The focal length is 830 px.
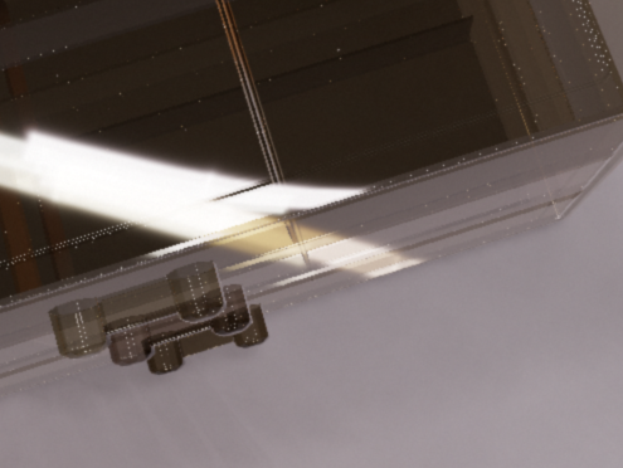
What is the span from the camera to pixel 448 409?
0.825ft

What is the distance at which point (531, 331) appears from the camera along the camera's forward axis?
0.836ft

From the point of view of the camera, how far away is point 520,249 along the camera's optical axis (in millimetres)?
261

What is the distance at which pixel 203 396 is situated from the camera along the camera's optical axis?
258 mm

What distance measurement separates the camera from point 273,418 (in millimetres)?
255

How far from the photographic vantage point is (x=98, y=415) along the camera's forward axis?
0.259 metres

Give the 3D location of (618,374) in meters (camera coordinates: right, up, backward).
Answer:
(0.094, -0.043, -0.250)

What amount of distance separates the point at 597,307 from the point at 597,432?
3.8 centimetres

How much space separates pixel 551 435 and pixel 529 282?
0.156ft

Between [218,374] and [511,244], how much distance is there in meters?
0.101

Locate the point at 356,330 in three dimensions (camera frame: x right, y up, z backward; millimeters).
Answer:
(14, -30, -259)

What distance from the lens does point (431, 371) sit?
0.835 ft

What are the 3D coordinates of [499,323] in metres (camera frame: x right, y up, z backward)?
(0.058, -0.028, -0.256)

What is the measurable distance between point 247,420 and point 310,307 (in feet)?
0.130

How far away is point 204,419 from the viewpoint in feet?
0.842

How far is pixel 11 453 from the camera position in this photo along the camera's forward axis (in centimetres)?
25.9

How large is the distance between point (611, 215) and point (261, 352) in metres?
0.119
